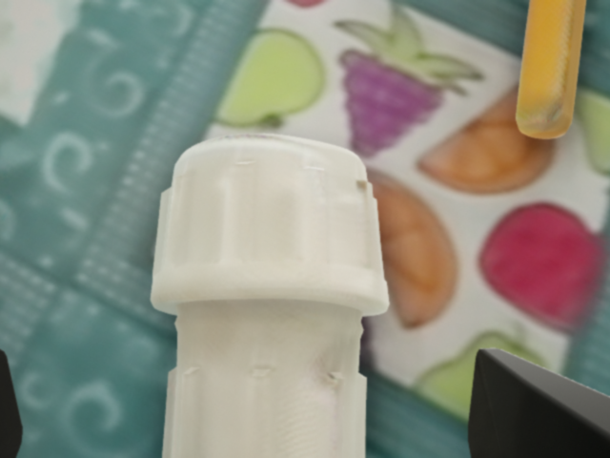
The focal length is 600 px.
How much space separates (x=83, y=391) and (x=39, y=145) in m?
0.055

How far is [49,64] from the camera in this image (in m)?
0.142

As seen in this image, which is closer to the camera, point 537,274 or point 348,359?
point 348,359

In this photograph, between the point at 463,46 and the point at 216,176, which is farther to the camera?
the point at 463,46

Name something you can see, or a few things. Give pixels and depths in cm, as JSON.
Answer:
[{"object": "white pipe coupling", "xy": [278, 215], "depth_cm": 9.3}, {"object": "orange pipe threader", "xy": [560, 65], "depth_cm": 11.8}]

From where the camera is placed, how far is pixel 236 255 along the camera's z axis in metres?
0.090

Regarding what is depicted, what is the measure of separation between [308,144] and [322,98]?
0.145 feet

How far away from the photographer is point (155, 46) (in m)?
0.143

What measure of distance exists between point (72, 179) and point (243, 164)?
2.32 inches

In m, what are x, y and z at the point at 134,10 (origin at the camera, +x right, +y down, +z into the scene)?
(-0.041, -0.052, 0.145)

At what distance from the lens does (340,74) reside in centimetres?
14.0

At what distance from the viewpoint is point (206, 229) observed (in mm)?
95

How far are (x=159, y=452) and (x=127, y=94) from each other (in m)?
0.079

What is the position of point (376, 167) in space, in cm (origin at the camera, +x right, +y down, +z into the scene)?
(1.6, -1.4, 13.5)

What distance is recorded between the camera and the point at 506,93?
0.455 ft

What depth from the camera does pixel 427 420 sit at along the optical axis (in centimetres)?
12.2

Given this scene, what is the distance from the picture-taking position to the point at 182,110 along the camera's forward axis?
0.455 feet

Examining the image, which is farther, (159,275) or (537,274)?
(537,274)
